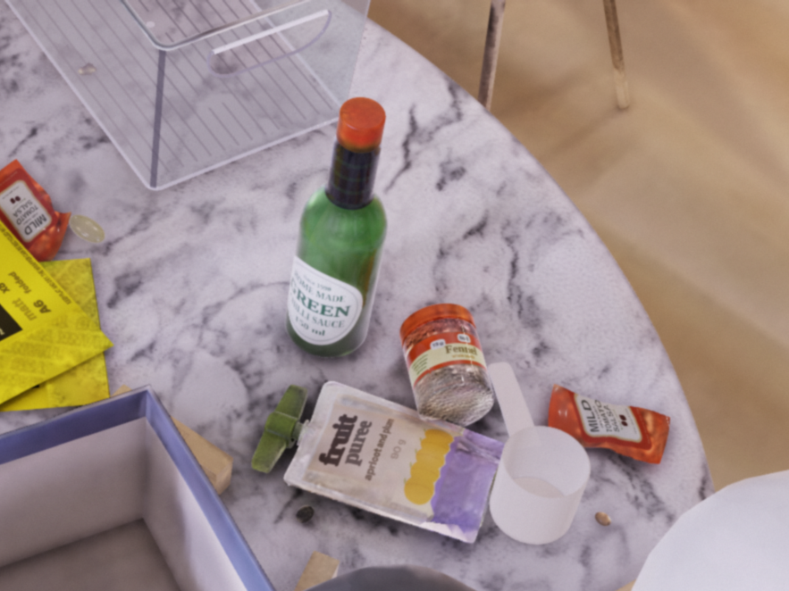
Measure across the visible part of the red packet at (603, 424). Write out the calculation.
Real size ≈ 6.9 cm
Endpoints: (548, 409), (666, 442)
Apparent size = √((666 - 548)² + (442 - 409)²) = 123 px
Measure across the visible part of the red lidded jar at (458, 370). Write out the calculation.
Real size ≈ 4.3 cm
Endpoints: (411, 382), (486, 363)
Apparent size = √((486 - 411)² + (382 - 363)²) = 77 px
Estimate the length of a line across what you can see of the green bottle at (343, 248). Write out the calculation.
Real size ≈ 4.7 cm
Endpoints: (296, 240), (382, 255)
Apparent size = √((382 - 296)² + (255 - 240)²) = 87 px
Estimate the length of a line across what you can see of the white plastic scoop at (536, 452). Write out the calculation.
Real size ≈ 4.5 cm
Endpoints: (502, 453), (586, 452)
Apparent size = √((586 - 502)² + (453 - 452)²) = 84 px
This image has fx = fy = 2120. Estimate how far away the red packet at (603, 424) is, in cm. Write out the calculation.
Distance = focal length · real size / apparent size = 2120 · 6.9 / 123 = 118.9 cm
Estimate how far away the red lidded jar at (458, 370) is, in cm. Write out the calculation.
Distance = focal length · real size / apparent size = 2120 · 4.3 / 77 = 118.4 cm
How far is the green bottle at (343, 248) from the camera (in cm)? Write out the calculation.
Distance = focal length · real size / apparent size = 2120 · 4.7 / 87 = 114.5 cm
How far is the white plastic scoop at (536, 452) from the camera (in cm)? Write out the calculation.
Distance = focal length · real size / apparent size = 2120 · 4.5 / 84 = 113.6 cm
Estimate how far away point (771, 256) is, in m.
2.326
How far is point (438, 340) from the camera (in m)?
1.175
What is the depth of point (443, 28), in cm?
247.8
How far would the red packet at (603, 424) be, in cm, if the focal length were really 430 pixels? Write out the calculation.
Distance = focal length · real size / apparent size = 430 · 6.9 / 123 = 24.1 cm
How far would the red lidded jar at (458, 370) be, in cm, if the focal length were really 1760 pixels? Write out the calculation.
Distance = focal length · real size / apparent size = 1760 · 4.3 / 77 = 98.3 cm
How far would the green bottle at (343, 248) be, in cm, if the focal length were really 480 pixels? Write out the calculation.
Distance = focal length · real size / apparent size = 480 · 4.7 / 87 = 25.9 cm
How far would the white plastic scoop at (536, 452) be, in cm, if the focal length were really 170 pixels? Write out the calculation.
Distance = focal length · real size / apparent size = 170 · 4.5 / 84 = 9.1 cm
